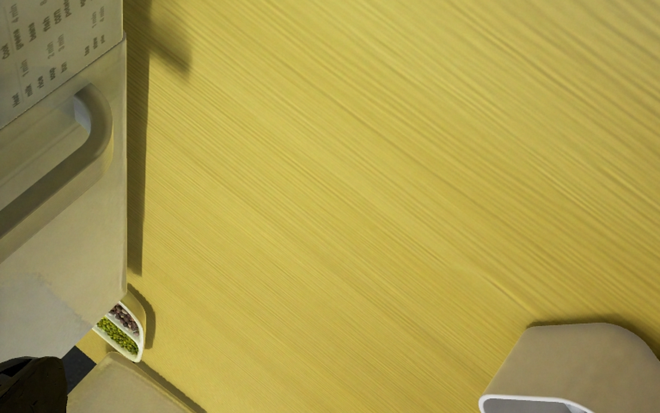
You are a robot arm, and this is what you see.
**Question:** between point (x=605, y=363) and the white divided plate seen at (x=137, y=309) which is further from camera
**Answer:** the white divided plate seen at (x=137, y=309)

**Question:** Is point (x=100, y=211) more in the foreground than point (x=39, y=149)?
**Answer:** no

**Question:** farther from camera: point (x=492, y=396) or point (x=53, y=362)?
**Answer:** point (x=492, y=396)

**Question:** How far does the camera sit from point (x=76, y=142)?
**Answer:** approximately 394 millimeters

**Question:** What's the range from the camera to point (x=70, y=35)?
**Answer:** approximately 323 millimeters

